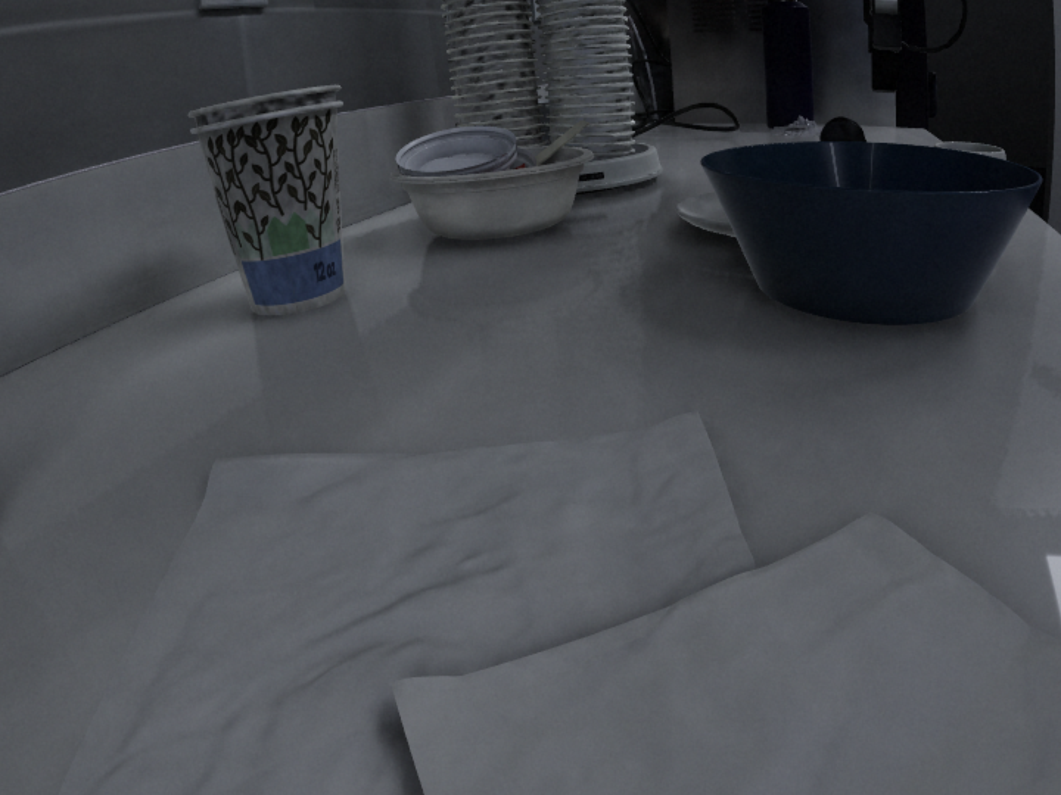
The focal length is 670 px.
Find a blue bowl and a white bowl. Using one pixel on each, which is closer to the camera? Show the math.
Blue bowl: pixel (876, 262), depth ≈ 24.8 cm
White bowl: pixel (436, 205), depth ≈ 46.3 cm
Depths: 24.8 < 46.3
Answer: blue bowl
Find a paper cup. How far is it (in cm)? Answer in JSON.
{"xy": [280, 139], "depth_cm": 32.4}
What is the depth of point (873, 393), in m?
0.216
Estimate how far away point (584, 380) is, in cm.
25.3
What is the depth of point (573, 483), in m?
0.188
